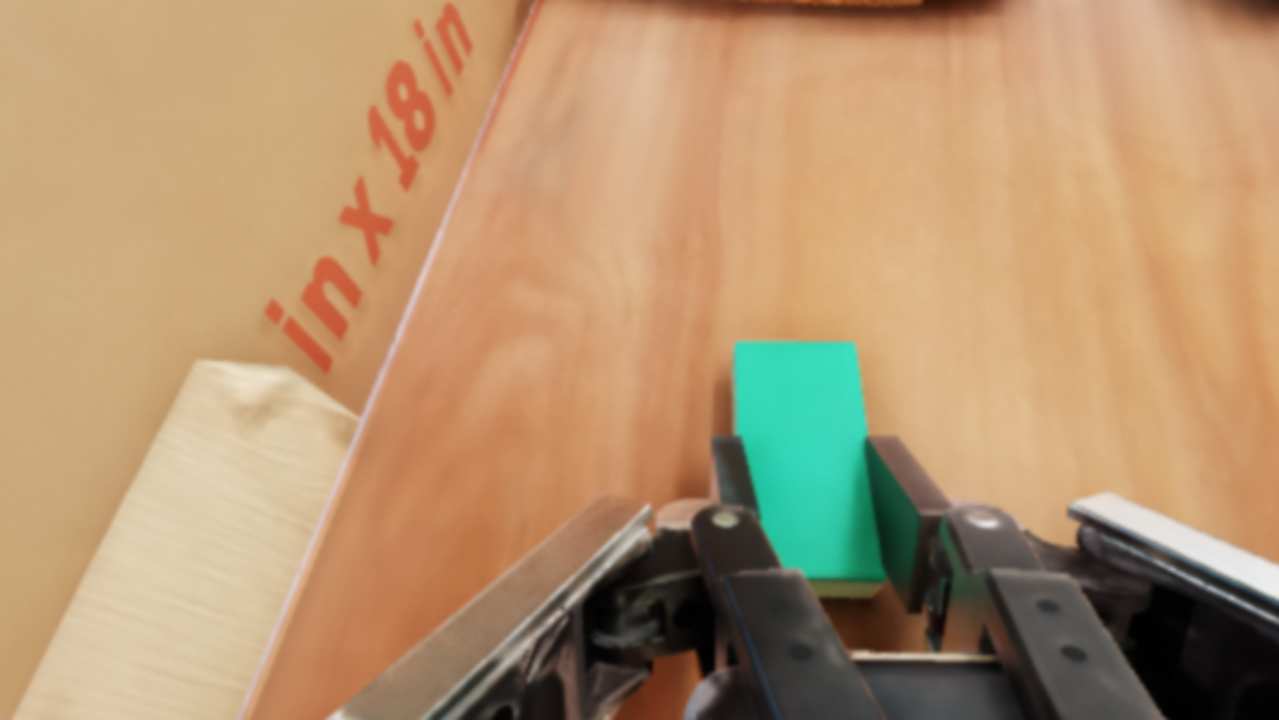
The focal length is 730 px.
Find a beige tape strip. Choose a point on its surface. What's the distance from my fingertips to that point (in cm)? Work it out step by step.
Where the fingertips would meet: at (800, 473), depth: about 16.8 cm
Beige tape strip: at (181, 641), depth: about 15.6 cm
Forward = object depth - fingertip depth = 15.6 - 16.8 = -1.2 cm
Right of the fingertips: about -13.5 cm
Down from the fingertips: about 3.5 cm
Total distance = sqrt(forward^2 + right^2 + down^2) = sqrt((-1.2)^2 + (-13.5)^2 + 3.5^2) = 14.0 cm
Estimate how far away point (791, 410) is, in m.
0.17
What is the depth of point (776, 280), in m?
0.21
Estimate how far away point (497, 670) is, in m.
0.09
